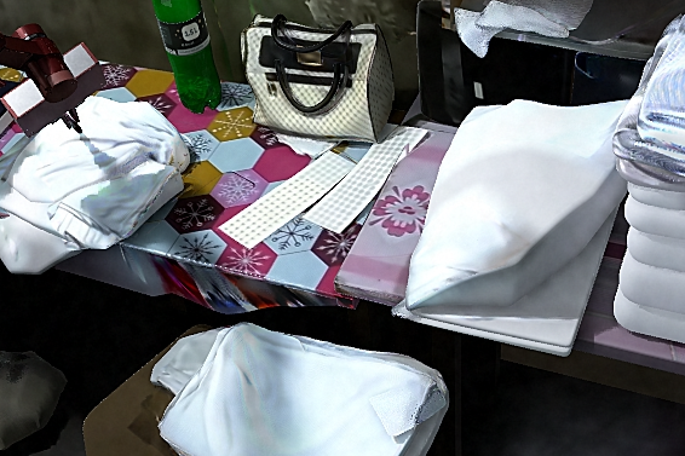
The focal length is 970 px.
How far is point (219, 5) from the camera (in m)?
1.935
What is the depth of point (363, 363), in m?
1.647
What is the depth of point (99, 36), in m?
2.128
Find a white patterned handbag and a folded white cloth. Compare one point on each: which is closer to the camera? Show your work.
White patterned handbag: pixel (277, 64), depth: about 179.4 cm
Folded white cloth: pixel (317, 442), depth: about 162.0 cm
Compare the depths: 162.0 < 179.4
Closer: folded white cloth
